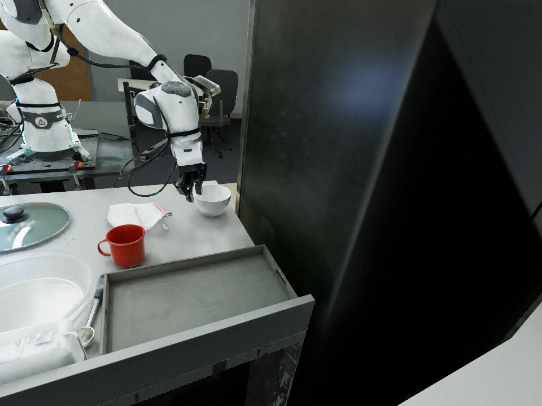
Query: which one closer to camera, the white bowl at x=216, y=193 or the red mug at x=121, y=248? Format: JSON
Result: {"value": "red mug"}
Query: closer one? the spot at pixel x=358, y=303 / the white towel at x=144, y=217
Format: JSON
Result: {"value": "spot at pixel x=358, y=303"}
Query: The spot at pixel x=396, y=350 and the spot at pixel x=25, y=393: which of them is farther from the lens? Format: JSON
Result: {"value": "spot at pixel x=396, y=350"}
Query: Depth-wise, which is further back, the spot at pixel x=249, y=319 or the spot at pixel x=451, y=217? Format: JSON
Result: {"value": "spot at pixel x=451, y=217"}
